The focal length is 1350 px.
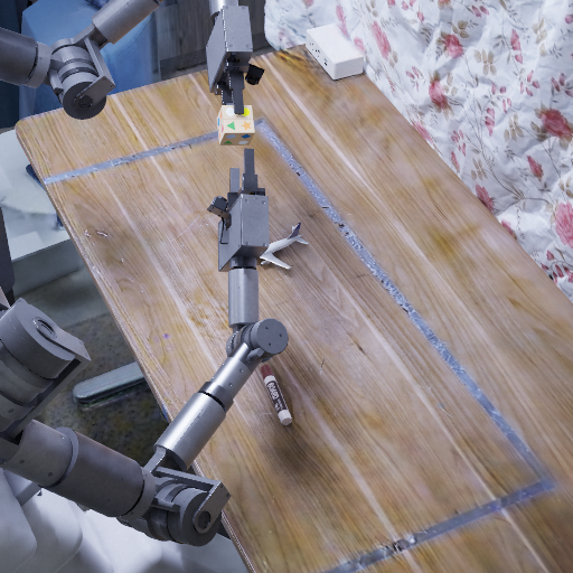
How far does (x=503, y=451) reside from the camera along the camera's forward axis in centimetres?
214.2

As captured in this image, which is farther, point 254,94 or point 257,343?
point 254,94

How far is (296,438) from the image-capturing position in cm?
216.2

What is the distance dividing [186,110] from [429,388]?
0.89 meters

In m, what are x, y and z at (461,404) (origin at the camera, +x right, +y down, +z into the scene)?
(0.288, 0.194, 2.213)

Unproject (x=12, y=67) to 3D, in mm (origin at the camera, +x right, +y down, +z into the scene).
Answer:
(-441, -352, 2171)

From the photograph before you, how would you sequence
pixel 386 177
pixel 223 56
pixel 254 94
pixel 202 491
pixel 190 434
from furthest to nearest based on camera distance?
pixel 254 94 → pixel 386 177 → pixel 223 56 → pixel 190 434 → pixel 202 491

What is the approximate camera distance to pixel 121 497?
1741 millimetres

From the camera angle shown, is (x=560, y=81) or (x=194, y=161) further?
(x=194, y=161)

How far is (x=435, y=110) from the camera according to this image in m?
2.58

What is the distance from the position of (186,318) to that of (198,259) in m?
0.15

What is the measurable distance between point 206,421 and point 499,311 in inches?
26.23

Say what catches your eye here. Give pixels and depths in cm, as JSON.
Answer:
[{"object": "white power socket box", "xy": [335, 63], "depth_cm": 283.0}, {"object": "toy airplane", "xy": [276, 246], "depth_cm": 245.7}, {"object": "toy cube", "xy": [235, 131], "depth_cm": 216.7}, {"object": "marker", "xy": [281, 407], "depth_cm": 218.2}]

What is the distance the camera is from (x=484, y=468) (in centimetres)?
211.8

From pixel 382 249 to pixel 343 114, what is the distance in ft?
1.36

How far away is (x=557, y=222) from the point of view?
235.0cm

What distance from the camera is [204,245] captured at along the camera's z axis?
8.171ft

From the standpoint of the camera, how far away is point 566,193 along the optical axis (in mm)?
2302
